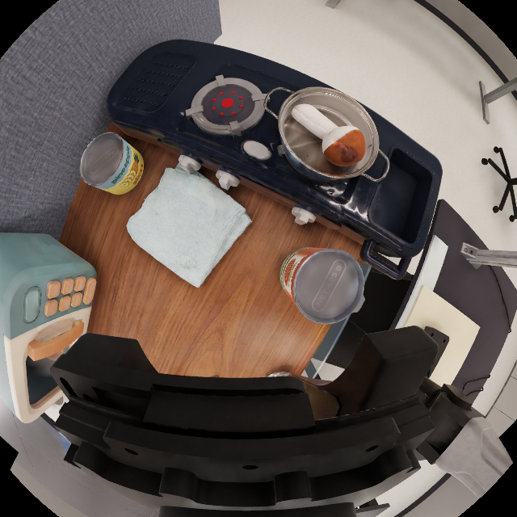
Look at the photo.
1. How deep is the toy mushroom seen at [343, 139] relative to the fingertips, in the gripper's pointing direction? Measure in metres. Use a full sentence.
The fingertips would draw even with the toy mushroom seen at [343, 139] after a forward move of 0.077 metres.
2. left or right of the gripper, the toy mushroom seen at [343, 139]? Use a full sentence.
To bring the tool in line with the toy mushroom seen at [343, 139], nudge it right.
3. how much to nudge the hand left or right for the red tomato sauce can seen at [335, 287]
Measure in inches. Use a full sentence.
To be in line with the red tomato sauce can seen at [335, 287], the fingertips should slide 2.8 inches right.
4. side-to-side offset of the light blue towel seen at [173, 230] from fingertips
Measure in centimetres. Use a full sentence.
Lining my fingers up with the light blue towel seen at [173, 230] takes a sideways move of 8.8 centimetres left.
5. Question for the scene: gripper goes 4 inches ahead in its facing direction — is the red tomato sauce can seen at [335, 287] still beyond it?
nope
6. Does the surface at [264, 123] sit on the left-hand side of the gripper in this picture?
nope
